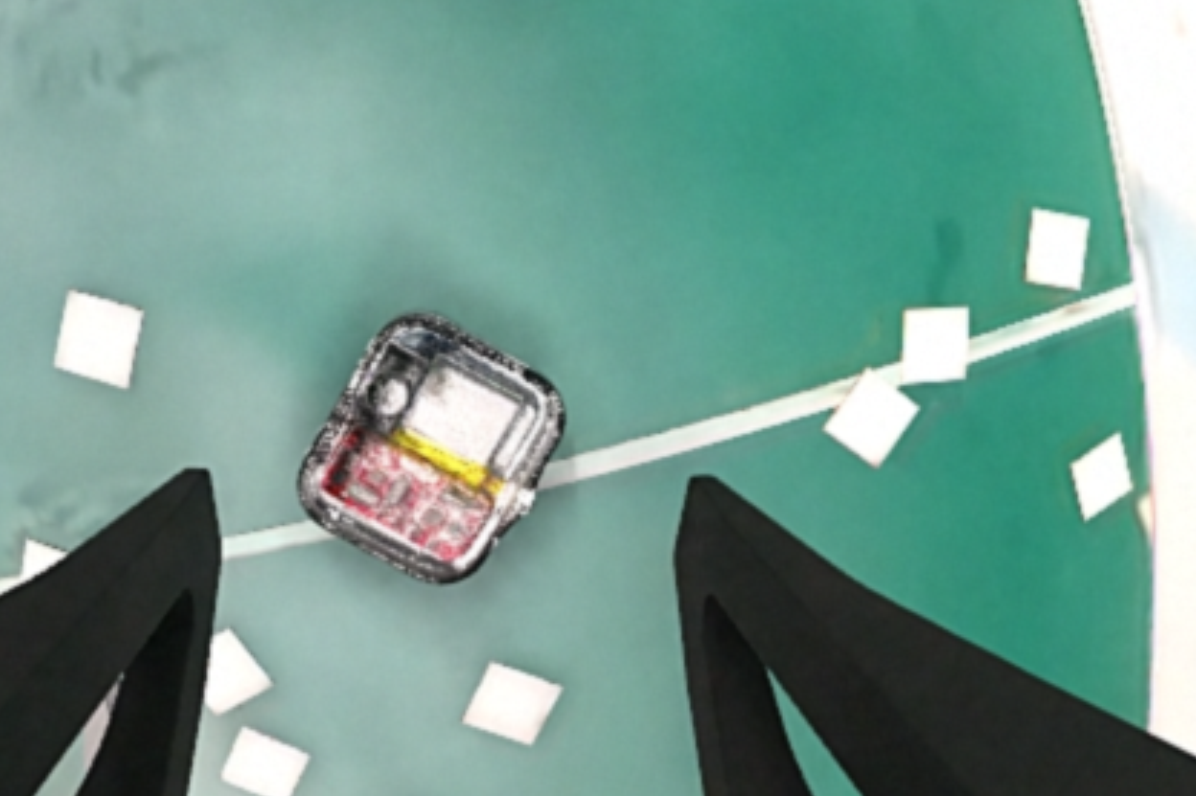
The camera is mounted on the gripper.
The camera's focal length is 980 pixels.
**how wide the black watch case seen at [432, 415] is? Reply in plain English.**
The black watch case seen at [432, 415] is approximately 3.9 centimeters in width.

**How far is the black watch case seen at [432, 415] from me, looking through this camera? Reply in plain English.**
Seen from the camera, the black watch case seen at [432, 415] lies at a depth of 17.6 centimeters.

